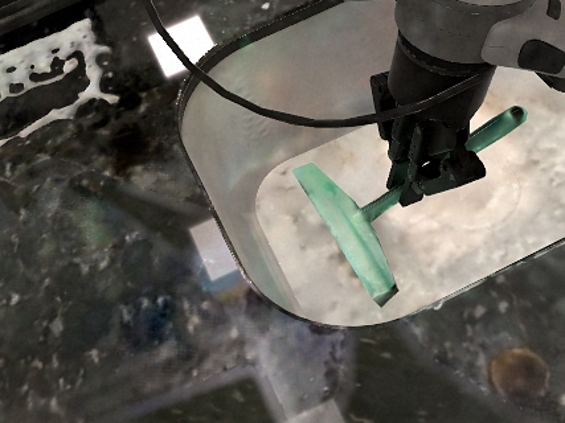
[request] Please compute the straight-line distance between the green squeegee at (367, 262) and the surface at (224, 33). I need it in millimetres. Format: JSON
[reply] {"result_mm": 233}
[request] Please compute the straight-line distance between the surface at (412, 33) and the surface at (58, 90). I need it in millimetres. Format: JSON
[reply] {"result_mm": 313}
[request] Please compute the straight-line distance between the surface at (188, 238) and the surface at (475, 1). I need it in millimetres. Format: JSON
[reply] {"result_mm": 253}
